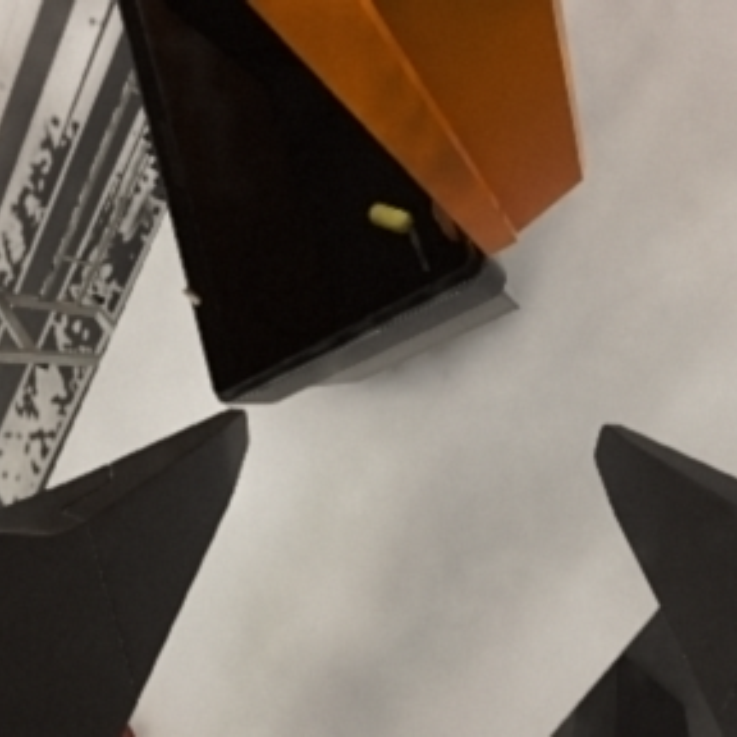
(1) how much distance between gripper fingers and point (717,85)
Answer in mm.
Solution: It measures 330 mm.
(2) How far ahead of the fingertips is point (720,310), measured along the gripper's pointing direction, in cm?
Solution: About 17.8 cm, forward only.
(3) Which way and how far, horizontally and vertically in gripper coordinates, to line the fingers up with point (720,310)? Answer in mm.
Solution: Shift 194 mm to the right and 19 mm down.
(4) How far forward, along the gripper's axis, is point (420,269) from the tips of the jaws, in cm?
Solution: Estimated 27.7 cm.
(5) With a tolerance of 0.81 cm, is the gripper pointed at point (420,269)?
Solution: no
